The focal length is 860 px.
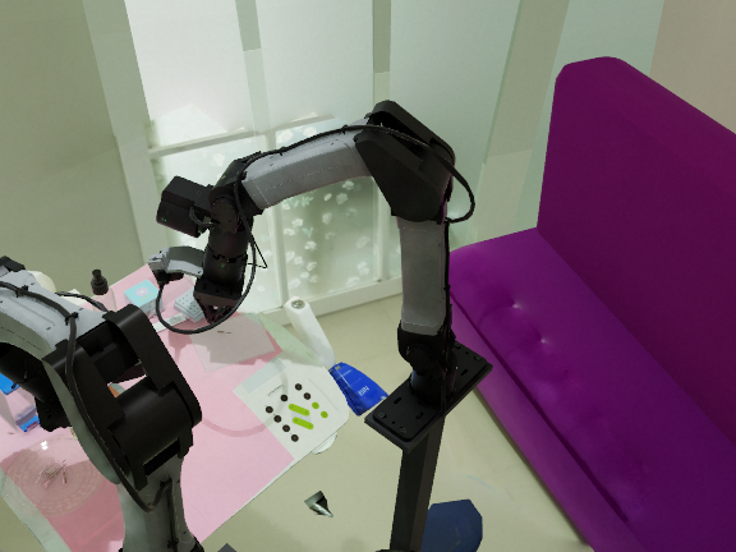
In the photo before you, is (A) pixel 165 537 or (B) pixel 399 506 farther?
(B) pixel 399 506

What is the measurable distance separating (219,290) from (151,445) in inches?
19.36

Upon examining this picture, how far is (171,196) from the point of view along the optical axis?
113.7cm

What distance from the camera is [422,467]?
1.361 metres

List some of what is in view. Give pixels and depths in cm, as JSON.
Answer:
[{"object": "clear round dish", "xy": [23, 465], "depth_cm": 113.1}, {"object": "clear rectangular plate", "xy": [235, 348], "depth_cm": 131.3}, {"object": "white elongated container", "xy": [320, 346], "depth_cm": 140.3}]

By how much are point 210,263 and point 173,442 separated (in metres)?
0.457

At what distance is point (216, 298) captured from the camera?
1.190m

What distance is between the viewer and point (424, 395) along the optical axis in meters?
1.240

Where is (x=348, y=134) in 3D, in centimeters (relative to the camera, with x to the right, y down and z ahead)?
(-2.3, -16.6, 100.6)

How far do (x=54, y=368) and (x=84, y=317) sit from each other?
0.072m

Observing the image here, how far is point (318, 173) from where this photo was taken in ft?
3.402

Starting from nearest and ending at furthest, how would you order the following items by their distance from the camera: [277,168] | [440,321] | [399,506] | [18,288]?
[18,288]
[277,168]
[440,321]
[399,506]

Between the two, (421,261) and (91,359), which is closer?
(91,359)

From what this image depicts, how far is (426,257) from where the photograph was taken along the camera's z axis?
1.075 m

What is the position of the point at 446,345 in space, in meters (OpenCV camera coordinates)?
(0.108, 0.096, 1.186)

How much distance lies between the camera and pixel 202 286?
1193 millimetres

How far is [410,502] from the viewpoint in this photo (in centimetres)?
144.3

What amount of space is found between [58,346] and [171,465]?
0.505ft
